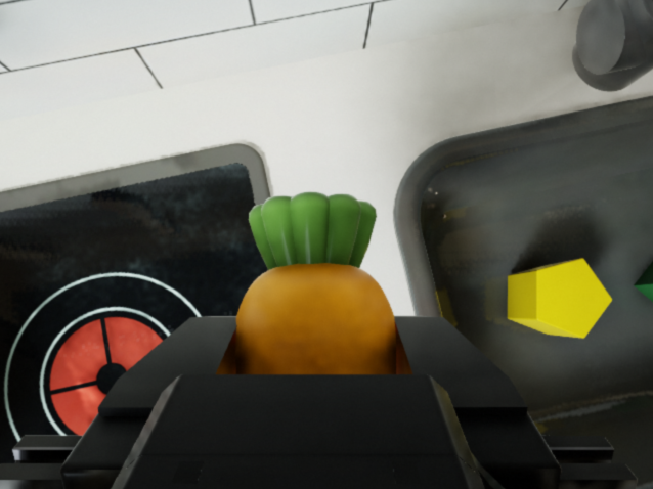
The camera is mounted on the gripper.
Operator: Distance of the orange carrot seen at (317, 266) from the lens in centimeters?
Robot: 10.7
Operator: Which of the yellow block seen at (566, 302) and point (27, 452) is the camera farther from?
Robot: yellow block seen at (566, 302)
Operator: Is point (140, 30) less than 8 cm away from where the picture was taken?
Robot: Nope
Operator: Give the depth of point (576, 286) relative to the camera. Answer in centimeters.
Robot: 25.0
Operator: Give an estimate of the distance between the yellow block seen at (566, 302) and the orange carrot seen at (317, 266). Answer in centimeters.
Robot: 18.9
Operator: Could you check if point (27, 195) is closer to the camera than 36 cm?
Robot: Yep
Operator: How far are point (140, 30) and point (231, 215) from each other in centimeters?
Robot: 8.2
